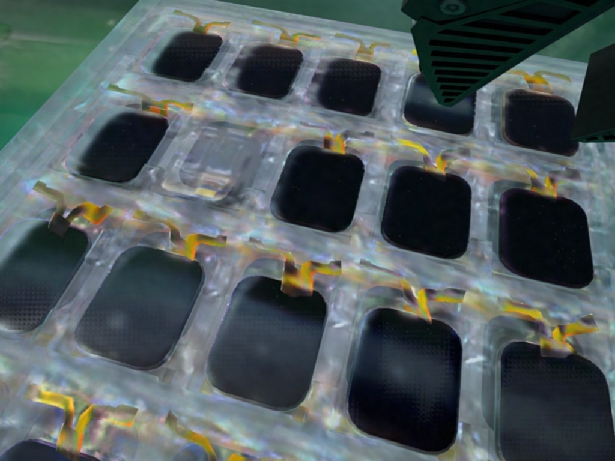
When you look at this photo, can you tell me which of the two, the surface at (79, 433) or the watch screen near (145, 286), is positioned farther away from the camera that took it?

The watch screen near (145, 286), it's more distant.

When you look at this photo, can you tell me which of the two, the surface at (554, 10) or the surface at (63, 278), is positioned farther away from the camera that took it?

The surface at (63, 278), it's more distant.

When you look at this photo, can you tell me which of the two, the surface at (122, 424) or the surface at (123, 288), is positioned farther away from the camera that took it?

The surface at (123, 288), it's more distant.

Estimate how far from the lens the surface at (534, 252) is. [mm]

169 millimetres or so.

